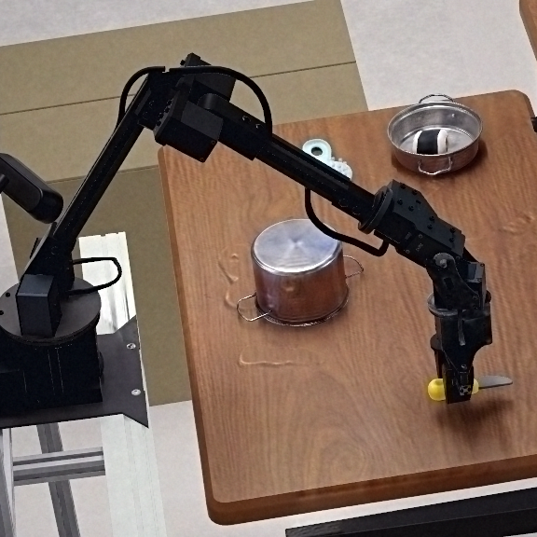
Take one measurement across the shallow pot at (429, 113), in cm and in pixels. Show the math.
Physical size ≈ 10.2 cm
Opposite edges: (398, 159), (476, 112)
Size in pixels = √((476 − 398)² + (159 − 112)²) = 91 px
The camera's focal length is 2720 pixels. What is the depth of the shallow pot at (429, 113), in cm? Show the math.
Depth = focal length × physical size ÷ size in pixels = 2720 × 10.2 ÷ 91 = 304.9 cm
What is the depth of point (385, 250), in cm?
246.3
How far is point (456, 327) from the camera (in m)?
2.502
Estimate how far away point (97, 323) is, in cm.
255.9
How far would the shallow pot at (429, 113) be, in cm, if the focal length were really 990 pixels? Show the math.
Depth = focal length × physical size ÷ size in pixels = 990 × 10.2 ÷ 91 = 111.0 cm
